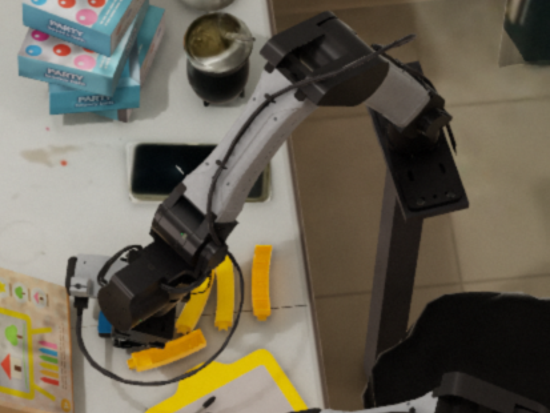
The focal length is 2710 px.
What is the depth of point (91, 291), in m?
3.124
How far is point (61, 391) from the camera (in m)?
3.140
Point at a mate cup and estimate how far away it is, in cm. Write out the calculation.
Pixel: (216, 68)
Opposite edges: (218, 11), (218, 103)
Size in pixels = 103 - 11 = 92 px
Real size: about 11.5 cm
Distance from the camera = focal length * real size / size in pixels = 2710 * 11.5 / 92 = 338.8 cm
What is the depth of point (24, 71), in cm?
326.7
